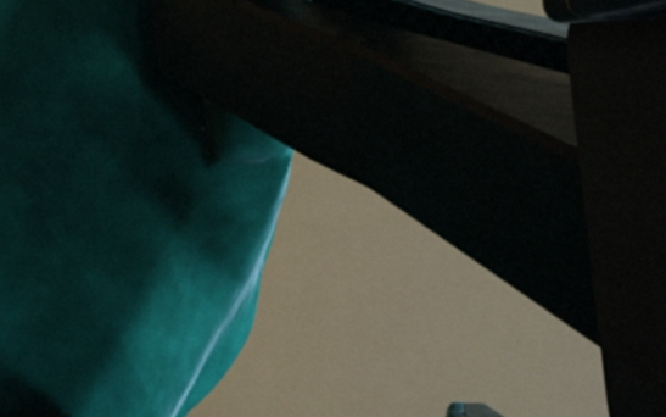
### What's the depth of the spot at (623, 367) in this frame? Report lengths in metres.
0.052 m, roughly.

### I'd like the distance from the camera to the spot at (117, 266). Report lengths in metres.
Estimated at 0.139 m.

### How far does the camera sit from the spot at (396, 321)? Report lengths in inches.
Close to 17.3 in.

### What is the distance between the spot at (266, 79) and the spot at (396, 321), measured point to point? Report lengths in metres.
About 0.328 m.

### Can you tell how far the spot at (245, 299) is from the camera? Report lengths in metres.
It's 0.165 m away.

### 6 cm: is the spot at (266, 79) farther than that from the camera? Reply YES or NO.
YES

